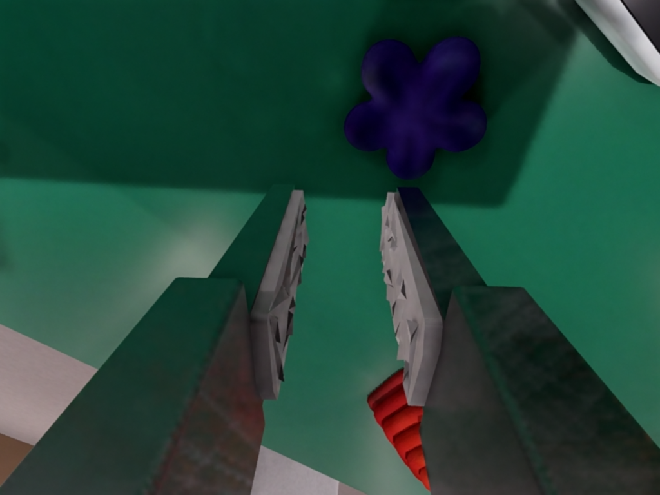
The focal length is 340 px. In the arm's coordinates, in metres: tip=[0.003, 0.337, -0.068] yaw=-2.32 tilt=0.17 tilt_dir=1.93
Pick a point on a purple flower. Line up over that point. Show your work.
Purple flower: at (428, 122)
Spot straight below the gripper: (352, 166)
Gap right in the picture ~ 0.017 m
Gap up in the picture ~ 0.016 m
Picture right, in the arm's axes = (cos(yaw), sin(yaw)) = (cos(-2.32), sin(-2.32)) = (-0.681, -0.732)
Picture up, in the arm's axes = (-sin(yaw), cos(yaw)) = (0.732, -0.681)
Move = gap right * picture right + gap up * picture up = 0.017 * (-0.681, -0.732) + 0.016 * (0.732, -0.681) = (0.000, -0.023) m
Target = tip + move = (0.003, 0.337) + (0.000, -0.023) = (0.003, 0.314) m
Distance to move = sqrt(0.000**2 + (-0.023)**2) = 0.023 m
Lined up before moving (within 0.02 m)? 0.023 >= 0.02, so no
